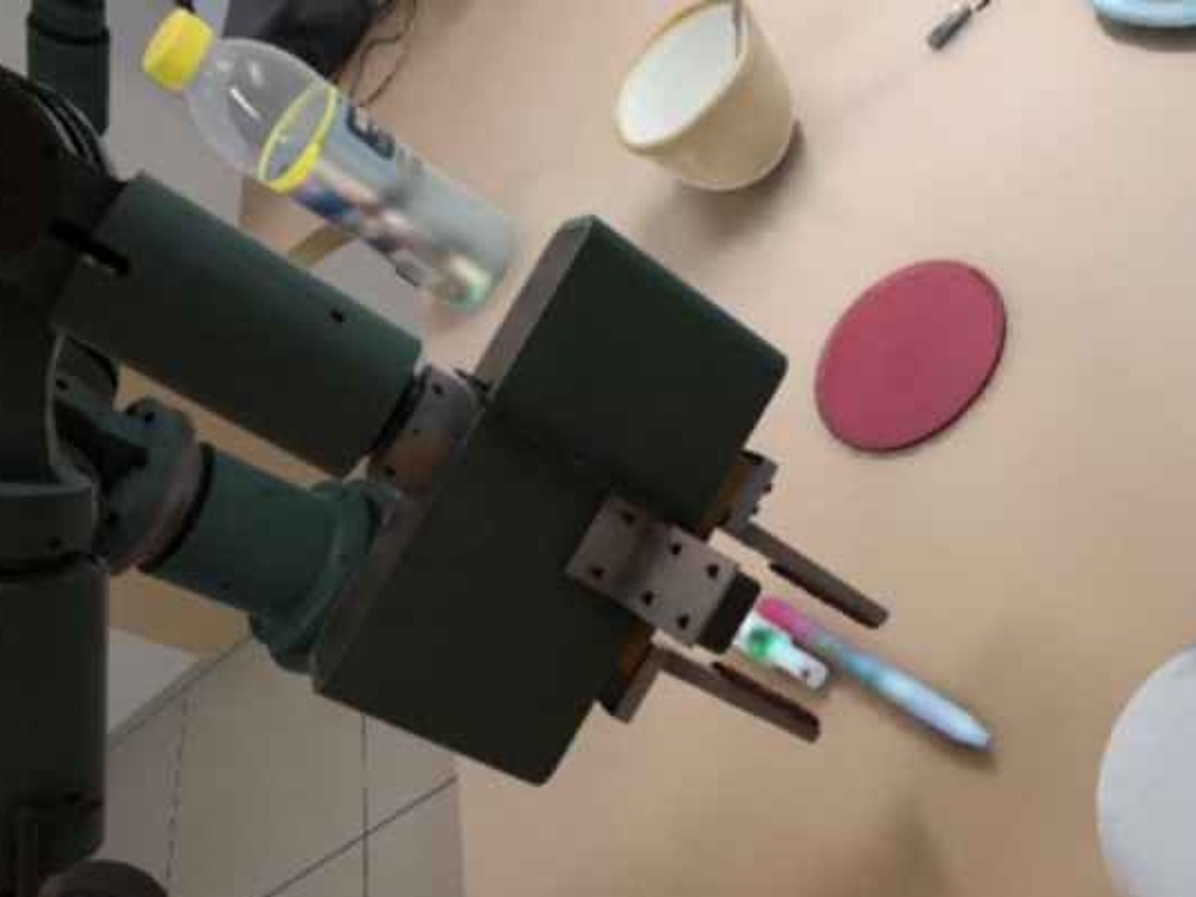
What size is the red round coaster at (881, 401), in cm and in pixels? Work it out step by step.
Real span ≈ 9.3 cm
Edge pixels: (832, 433), (988, 277)
Apparent span = √((988 − 832)² + (433 − 277)²) = 221 px
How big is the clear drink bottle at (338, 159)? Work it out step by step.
Real span ≈ 21.0 cm
Edge pixels: (196, 66), (507, 270)
Apparent span = √((507 − 196)² + (270 − 66)²) = 372 px
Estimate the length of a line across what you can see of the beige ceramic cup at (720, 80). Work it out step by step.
Real span ≈ 8.6 cm
Edge pixels: (673, 176), (754, 13)
Apparent span = √((754 − 673)² + (176 − 13)²) = 182 px
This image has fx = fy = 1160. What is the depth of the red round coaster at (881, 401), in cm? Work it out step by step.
Distance from the camera = focal length × real span / apparent span = 1160 × 9.3 / 221 = 48.8 cm
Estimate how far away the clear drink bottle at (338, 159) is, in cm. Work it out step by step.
Distance from the camera = focal length × real span / apparent span = 1160 × 21.0 / 372 = 65.5 cm
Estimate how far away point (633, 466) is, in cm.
33.5
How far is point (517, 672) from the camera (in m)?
0.34
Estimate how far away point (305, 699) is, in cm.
216.4
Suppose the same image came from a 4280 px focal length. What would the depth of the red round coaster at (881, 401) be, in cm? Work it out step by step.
Distance from the camera = focal length × real span / apparent span = 4280 × 9.3 / 221 = 180.1 cm
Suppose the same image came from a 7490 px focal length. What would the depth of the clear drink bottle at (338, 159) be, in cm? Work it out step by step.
Distance from the camera = focal length × real span / apparent span = 7490 × 21.0 / 372 = 422.8 cm
